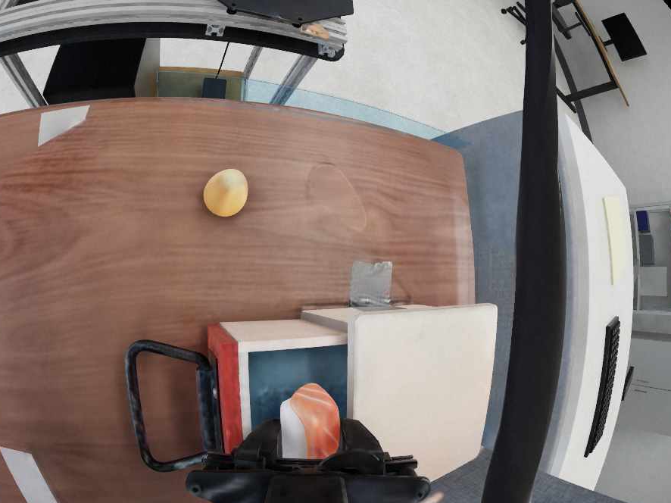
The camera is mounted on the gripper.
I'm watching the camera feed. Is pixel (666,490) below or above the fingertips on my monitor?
below
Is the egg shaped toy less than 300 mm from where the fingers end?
yep
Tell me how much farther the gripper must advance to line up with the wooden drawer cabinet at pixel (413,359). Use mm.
18
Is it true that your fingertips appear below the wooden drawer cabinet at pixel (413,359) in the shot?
yep
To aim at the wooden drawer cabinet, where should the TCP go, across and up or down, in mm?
66 to the right, 44 up
